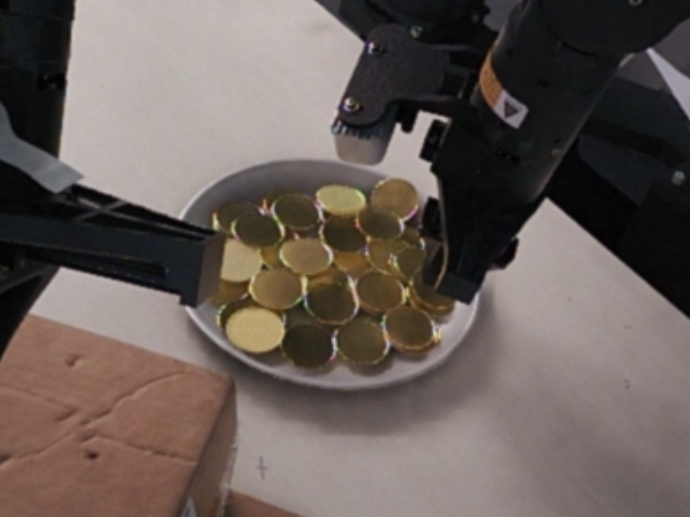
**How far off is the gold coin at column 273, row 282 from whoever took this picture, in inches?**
~22.3 inches.

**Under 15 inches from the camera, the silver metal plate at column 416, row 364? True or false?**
False.

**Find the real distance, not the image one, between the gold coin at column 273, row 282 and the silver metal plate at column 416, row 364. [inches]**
~4.1 inches.

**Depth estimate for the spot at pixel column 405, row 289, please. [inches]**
~23.4 inches.

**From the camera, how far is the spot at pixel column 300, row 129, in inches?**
~27.4 inches.

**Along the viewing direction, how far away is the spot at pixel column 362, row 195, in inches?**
~25.5 inches.

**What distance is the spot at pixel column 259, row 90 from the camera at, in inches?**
~28.4 inches.

